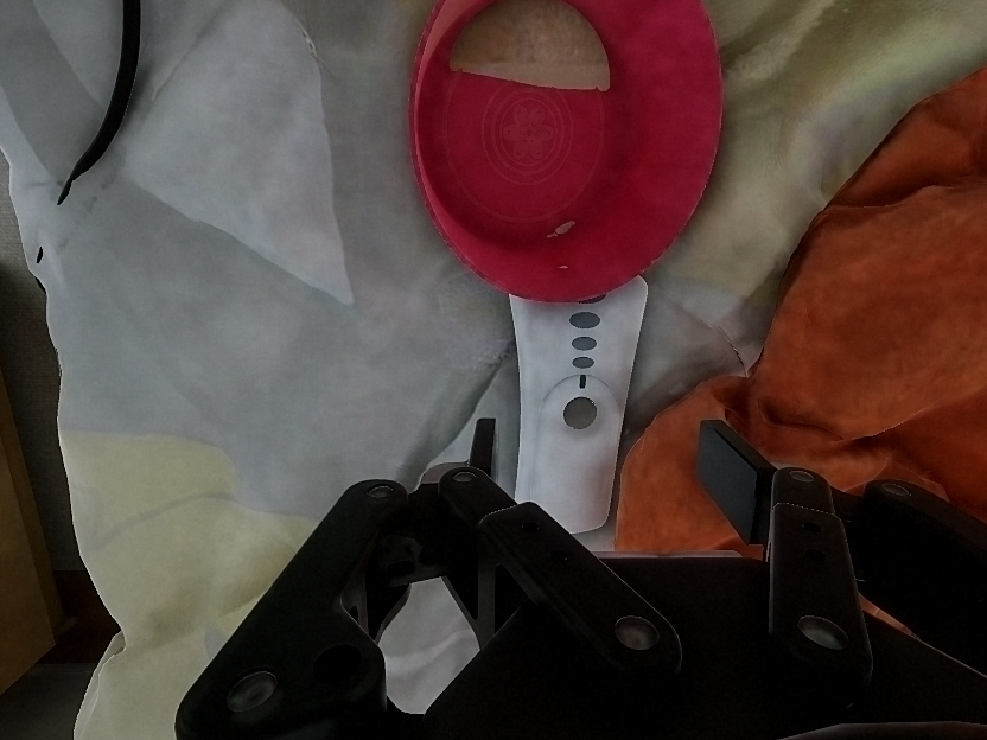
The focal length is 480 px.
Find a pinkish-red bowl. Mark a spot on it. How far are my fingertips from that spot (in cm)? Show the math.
Where the fingertips would meet: pixel (596, 440), depth: about 16.7 cm
Pinkish-red bowl: pixel (488, 142), depth: about 19.5 cm
Ahead = object depth - fingertip depth = 19.5 - 16.7 = 2.8 cm
Right of the fingertips: about -4.0 cm
Down from the fingertips: about -11.4 cm
Straight-line distance = sqrt(ahead^2 + right^2 + down^2) = sqrt(2.8^2 + (-4.0)^2 + (-11.4)^2) = 12.4 cm
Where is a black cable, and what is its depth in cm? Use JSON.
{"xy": [131, 0], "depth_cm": 16.3}
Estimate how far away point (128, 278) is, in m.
0.21
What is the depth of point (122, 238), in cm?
20.3
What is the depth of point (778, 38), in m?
0.19
